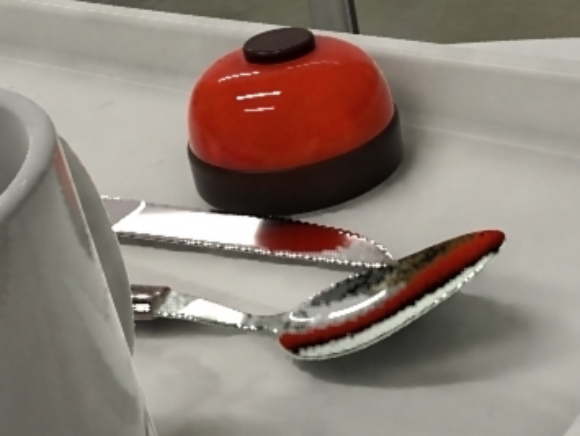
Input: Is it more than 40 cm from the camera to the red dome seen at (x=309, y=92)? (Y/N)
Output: N.
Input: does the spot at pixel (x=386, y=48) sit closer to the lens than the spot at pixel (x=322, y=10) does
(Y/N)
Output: Y.
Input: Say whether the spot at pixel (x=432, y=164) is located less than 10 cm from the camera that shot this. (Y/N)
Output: N.
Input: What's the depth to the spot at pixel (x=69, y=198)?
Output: ~11.8 cm.
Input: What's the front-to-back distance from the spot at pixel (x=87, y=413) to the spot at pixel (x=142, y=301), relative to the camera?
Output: ~13.3 cm.
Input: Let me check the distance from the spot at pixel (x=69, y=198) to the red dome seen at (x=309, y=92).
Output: ~17.1 cm.
